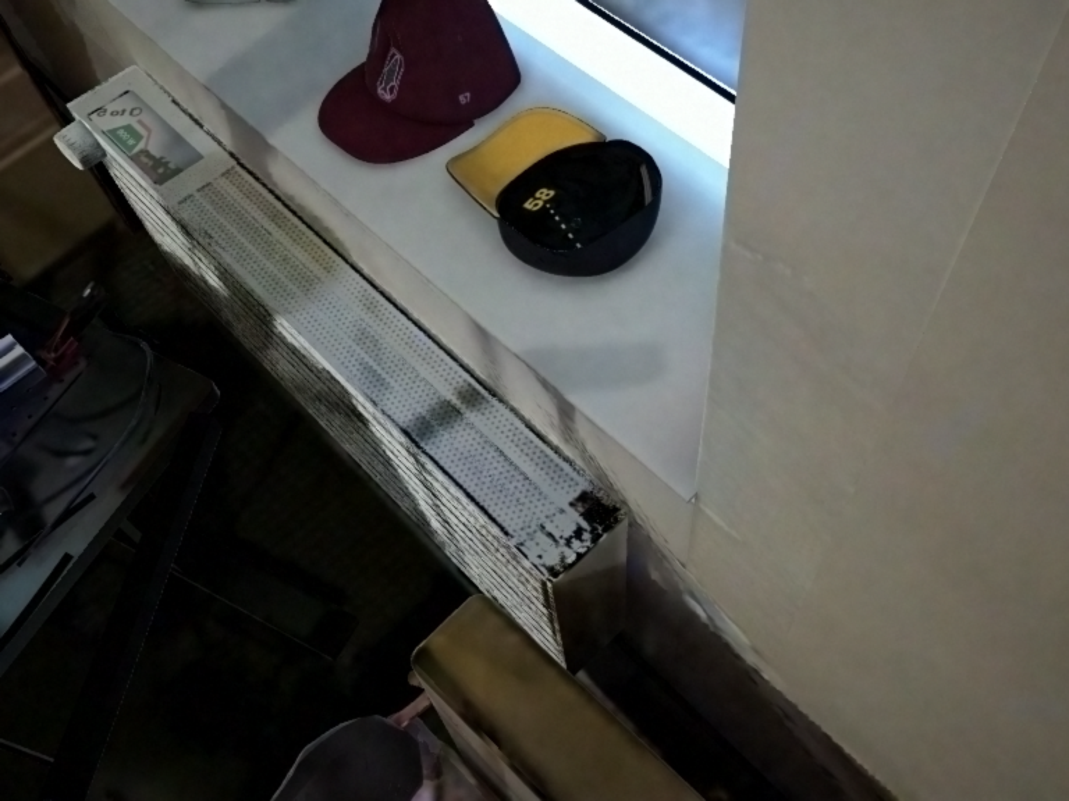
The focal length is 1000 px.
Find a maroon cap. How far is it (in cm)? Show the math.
Position in the image: (448, 71)
Edge pixels: (368, 48), (484, 116)
Size in the image = √((484 − 368)² + (116 − 48)²) = 134 px
Real size ≈ 16.6 cm
Depth = focal length × real size ÷ size in the image = 1000 × 16.6 ÷ 134 = 123.9 cm
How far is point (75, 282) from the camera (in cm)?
212.3
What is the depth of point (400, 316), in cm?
128.5
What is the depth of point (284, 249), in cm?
135.3
